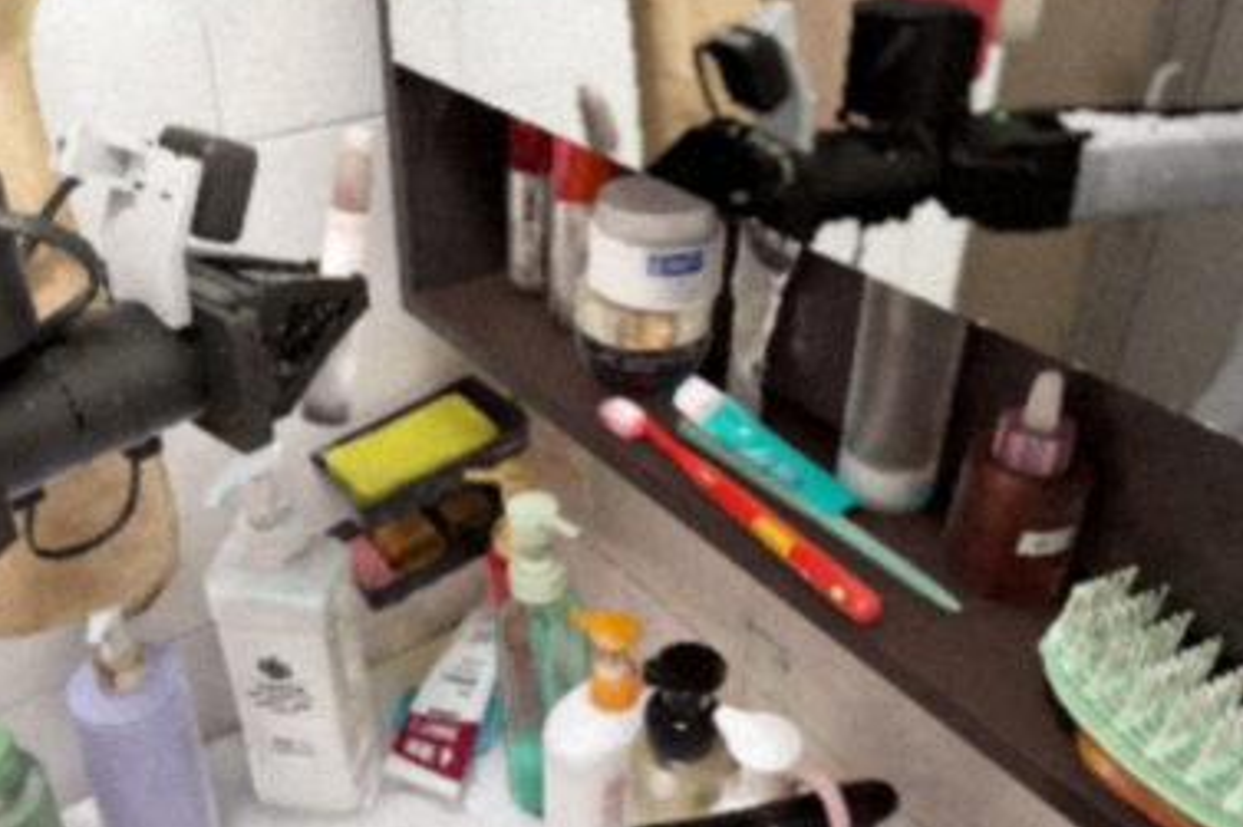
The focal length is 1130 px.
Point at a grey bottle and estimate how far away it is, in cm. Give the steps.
Position in the image: (898, 479)
Edges: (850, 389), (948, 408)
Span in the image = sqrt((948 - 850)^2 + (408 - 389)^2) = 100 px
True span ≈ 4.2 cm
Depth = focal length * true span / span in the image = 1130 * 4.2 / 100 = 47.5 cm
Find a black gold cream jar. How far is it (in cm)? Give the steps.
Position in the image: (618, 367)
Edges: (580, 353), (698, 364)
Span in the image = sqrt((698 - 580)^2 + (364 - 353)^2) = 119 px
True span ≈ 6.2 cm
Depth = focal length * true span / span in the image = 1130 * 6.2 / 119 = 58.9 cm
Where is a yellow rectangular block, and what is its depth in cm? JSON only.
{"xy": [436, 446], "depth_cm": 75.4}
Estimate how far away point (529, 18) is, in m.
0.51
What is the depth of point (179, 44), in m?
0.61
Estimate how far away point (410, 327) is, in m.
0.79
